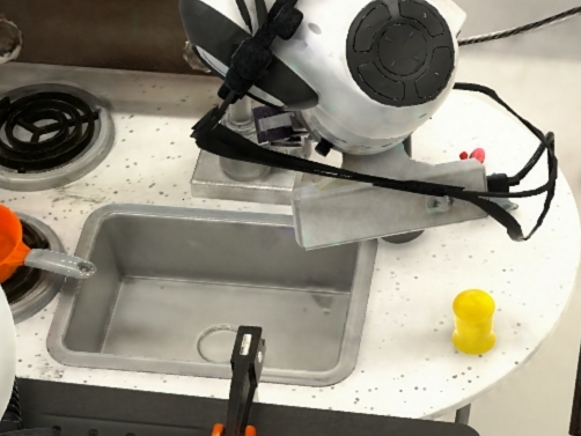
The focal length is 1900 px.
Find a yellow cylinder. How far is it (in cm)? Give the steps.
Pixel: (479, 324)
Edges: (473, 289), (473, 354)
Span in pixels = 354 − 289 = 65 px
True span ≈ 5.4 cm
Distance from the camera = focal length × true span / span in pixels = 1900 × 5.4 / 65 = 157.8 cm
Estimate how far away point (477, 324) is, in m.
1.483
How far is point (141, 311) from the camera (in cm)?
165.2
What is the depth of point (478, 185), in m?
1.323
